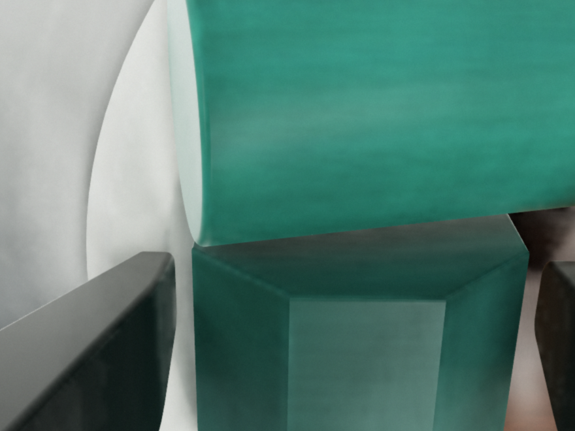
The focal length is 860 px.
(1) Compute the displacement from the fingertips to point <189, 377> in the end-effector frame.
A: 2.3 cm left, then 1.7 cm down, then 0.6 cm forward B: 2.3 cm right, then 1.7 cm down, then 0.6 cm forward
Solution: A
(2) Measure how far point <554, 210> is from the gripper's fingertips.
A: 2.8 cm B: 6.1 cm
Solution: A
(3) Compute the up-down displacement of point <85, 105> from the gripper's pointing axis in the tool frame.
Solution: 1.9 cm up
(4) How far is point <85, 105> beyond where the jaws currently end, along the gripper axis?
Solution: 2.1 cm
